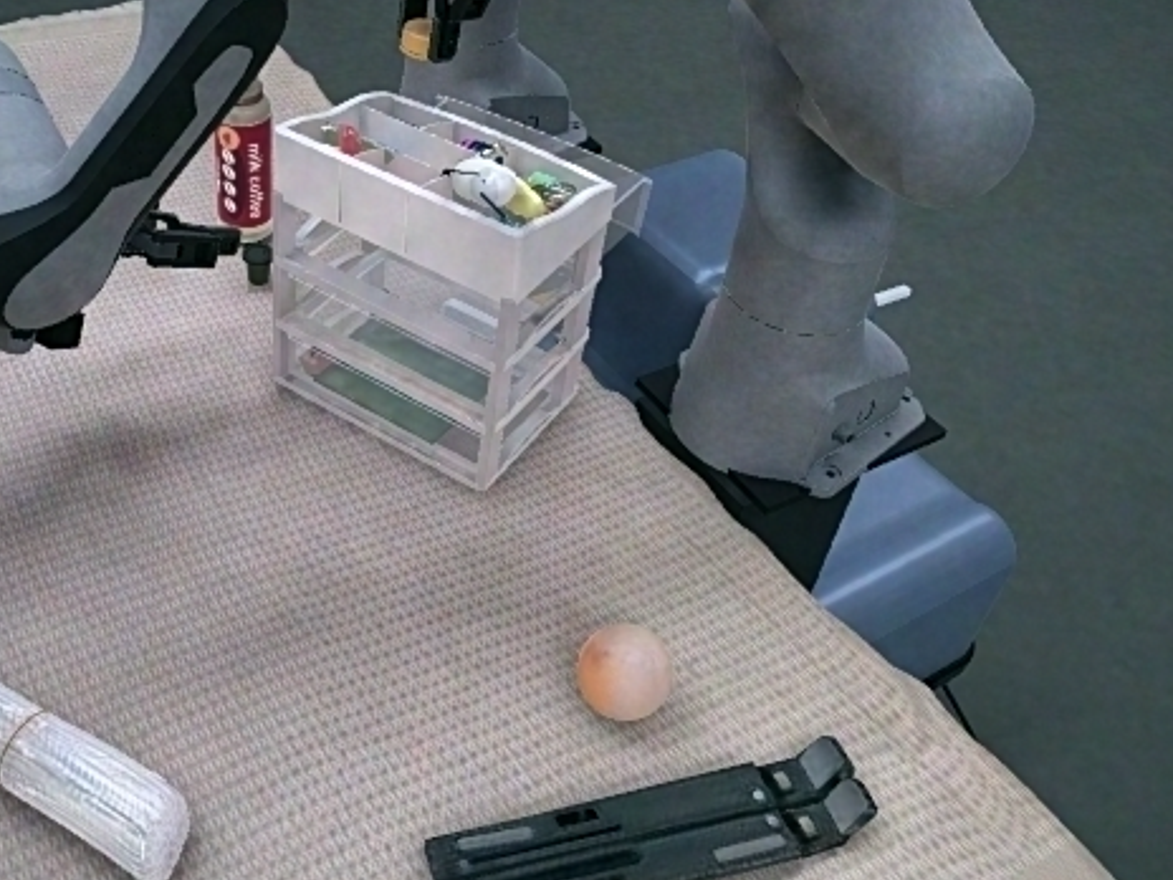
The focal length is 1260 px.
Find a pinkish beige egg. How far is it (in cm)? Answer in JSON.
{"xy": [628, 676], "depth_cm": 79.4}
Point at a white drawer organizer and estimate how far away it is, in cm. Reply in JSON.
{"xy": [476, 287], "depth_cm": 87.5}
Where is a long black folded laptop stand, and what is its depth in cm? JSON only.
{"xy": [595, 850], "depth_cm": 74.7}
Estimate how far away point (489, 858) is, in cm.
73.8
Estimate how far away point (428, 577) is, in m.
0.914
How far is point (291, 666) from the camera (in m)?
0.848
